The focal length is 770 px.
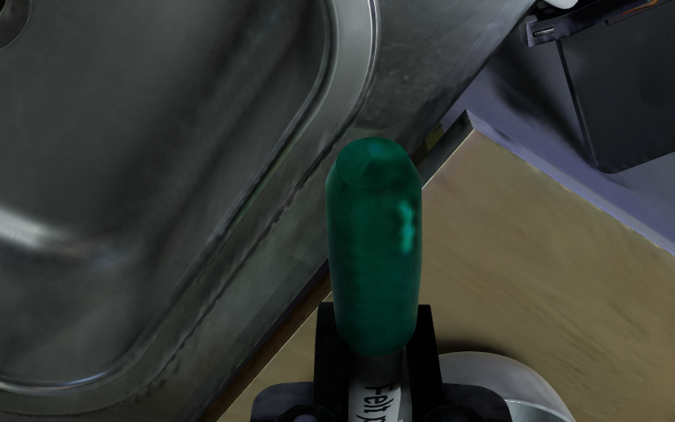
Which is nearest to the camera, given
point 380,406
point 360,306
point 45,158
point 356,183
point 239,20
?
point 356,183

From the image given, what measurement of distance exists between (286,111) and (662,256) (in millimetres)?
285

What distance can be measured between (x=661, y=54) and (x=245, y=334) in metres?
0.406

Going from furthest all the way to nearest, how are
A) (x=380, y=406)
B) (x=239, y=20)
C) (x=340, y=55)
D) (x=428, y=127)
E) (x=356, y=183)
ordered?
(x=239, y=20), (x=428, y=127), (x=340, y=55), (x=380, y=406), (x=356, y=183)

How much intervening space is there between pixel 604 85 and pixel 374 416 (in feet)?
1.722

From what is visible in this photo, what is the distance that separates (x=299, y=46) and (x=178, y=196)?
186mm

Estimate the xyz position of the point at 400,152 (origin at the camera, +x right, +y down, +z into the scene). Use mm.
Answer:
(11, -10, 131)

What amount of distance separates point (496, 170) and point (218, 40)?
24.1 cm

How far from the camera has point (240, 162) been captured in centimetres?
53.5

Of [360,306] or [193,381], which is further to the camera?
[193,381]

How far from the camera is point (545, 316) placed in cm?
57.0

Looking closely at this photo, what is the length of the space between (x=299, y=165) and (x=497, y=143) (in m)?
0.125

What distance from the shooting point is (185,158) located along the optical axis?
637 millimetres

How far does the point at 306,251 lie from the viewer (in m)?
0.527

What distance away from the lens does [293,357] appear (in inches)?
22.88

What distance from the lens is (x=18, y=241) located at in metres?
0.676

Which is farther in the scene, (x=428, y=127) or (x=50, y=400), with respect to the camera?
(x=50, y=400)

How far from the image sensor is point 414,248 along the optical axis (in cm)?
14.0

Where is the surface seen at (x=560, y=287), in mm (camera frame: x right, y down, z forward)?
(162, 56, 554)

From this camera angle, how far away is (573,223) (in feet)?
1.706

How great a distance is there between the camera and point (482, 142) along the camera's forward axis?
47.9cm

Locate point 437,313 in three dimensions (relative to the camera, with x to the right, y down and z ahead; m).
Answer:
(0.073, 0.075, 0.562)

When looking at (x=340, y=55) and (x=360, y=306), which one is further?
(x=340, y=55)
